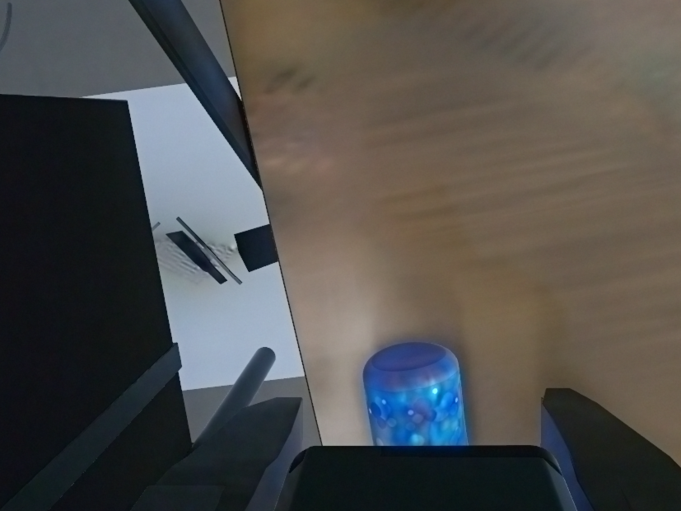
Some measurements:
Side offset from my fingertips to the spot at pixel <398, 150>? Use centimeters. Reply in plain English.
Something like 0.5 centimeters left.
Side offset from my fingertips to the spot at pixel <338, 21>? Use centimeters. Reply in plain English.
Something like 1.8 centimeters left.
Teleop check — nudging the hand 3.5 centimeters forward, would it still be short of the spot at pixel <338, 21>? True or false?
false
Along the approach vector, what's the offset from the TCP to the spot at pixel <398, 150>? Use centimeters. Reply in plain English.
Roughly 1.8 centimeters.
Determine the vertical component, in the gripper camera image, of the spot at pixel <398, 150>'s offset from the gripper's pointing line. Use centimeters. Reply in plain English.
6.0 centimeters up.
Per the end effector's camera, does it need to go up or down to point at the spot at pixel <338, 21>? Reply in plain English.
Up from the camera's view.
